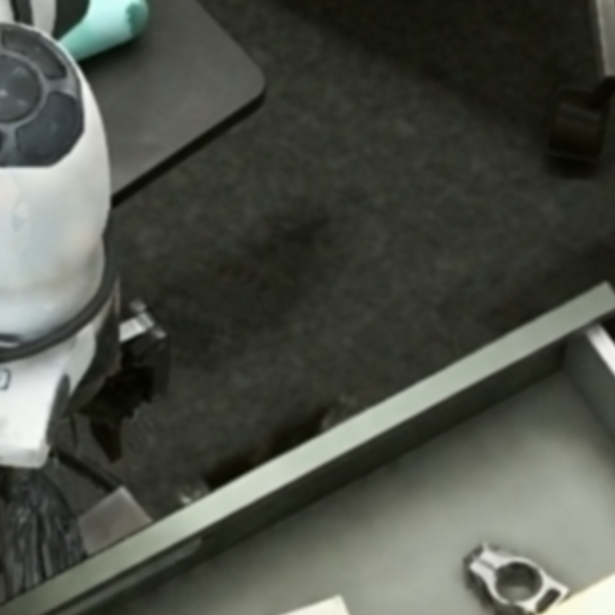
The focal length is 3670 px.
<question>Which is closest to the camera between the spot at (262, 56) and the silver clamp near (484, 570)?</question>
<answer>It looks like the silver clamp near (484, 570) is nearer.</answer>
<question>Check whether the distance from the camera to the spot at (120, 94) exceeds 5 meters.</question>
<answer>no</answer>
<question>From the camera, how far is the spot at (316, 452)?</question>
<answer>Roughly 1.88 meters.</answer>
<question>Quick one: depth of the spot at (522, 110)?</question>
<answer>Roughly 2.86 meters from the viewpoint.</answer>
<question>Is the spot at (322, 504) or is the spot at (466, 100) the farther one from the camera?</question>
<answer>That's the spot at (466, 100).</answer>
